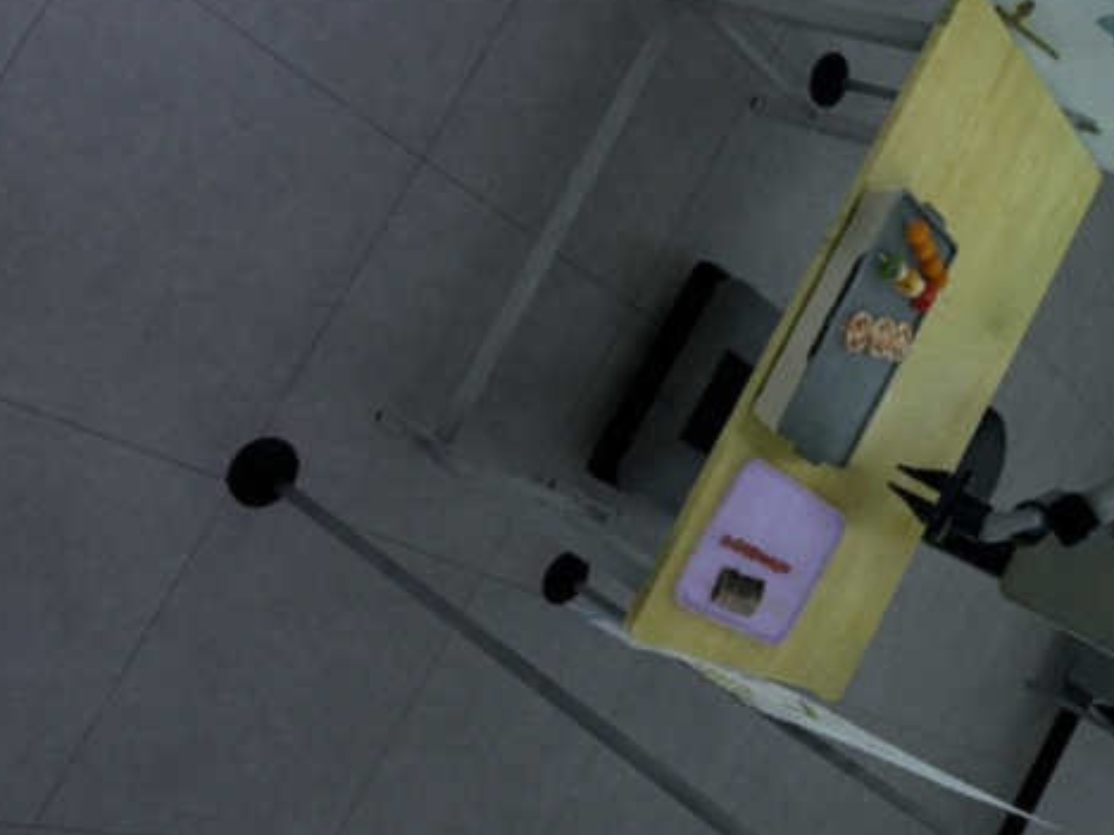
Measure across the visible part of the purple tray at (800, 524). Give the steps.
Real size ≈ 22.4 cm
Opposite edges: (723, 623), (800, 485)
Apparent size = √((800 − 723)² + (623 − 485)²) = 158 px
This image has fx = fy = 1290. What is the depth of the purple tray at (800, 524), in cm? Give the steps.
Depth = focal length × real size ÷ apparent size = 1290 × 22.4 ÷ 158 = 182.9 cm
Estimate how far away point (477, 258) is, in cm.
225.7
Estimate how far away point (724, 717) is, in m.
3.309
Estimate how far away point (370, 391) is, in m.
2.185
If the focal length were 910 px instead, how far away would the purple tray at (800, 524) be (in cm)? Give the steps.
Depth = focal length × real size ÷ apparent size = 910 × 22.4 ÷ 158 = 129.0 cm
